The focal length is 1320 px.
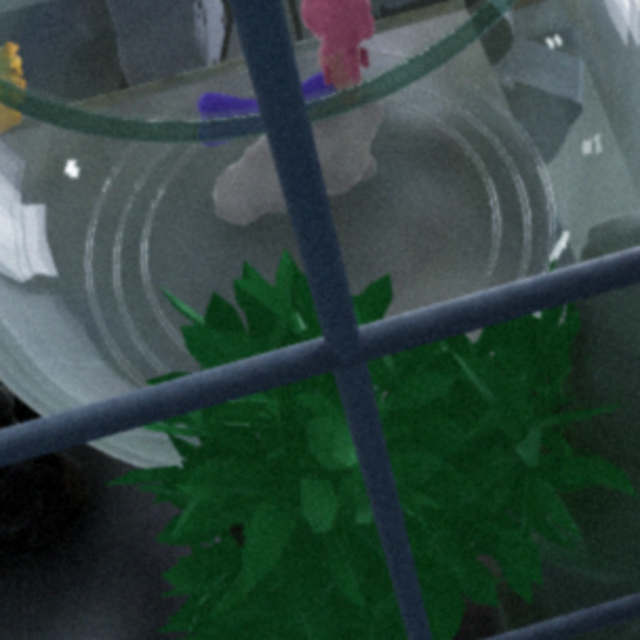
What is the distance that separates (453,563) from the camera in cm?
24.4

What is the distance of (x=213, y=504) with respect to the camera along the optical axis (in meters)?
0.224

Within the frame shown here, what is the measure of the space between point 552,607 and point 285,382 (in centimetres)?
25.0

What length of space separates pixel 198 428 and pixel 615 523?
0.089 meters

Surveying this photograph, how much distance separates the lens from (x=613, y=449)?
24.6 cm

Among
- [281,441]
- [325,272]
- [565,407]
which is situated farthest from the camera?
[565,407]

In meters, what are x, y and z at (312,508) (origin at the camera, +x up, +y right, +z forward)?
(-0.029, -0.001, 0.207)

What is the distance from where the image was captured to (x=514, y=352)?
233 mm

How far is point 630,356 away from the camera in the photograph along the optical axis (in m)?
0.229

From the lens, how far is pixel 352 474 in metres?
0.223

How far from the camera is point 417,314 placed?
0.075 meters

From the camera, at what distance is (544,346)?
239 mm

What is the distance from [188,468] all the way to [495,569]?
12.2 cm

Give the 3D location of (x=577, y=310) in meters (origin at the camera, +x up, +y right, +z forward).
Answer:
(0.002, 0.046, 0.234)

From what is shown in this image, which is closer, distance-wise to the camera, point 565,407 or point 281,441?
point 281,441

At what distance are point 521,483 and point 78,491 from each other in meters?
0.184

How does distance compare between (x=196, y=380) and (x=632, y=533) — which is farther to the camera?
(x=632, y=533)

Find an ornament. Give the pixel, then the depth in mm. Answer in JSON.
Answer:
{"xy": [337, 11], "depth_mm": 366}
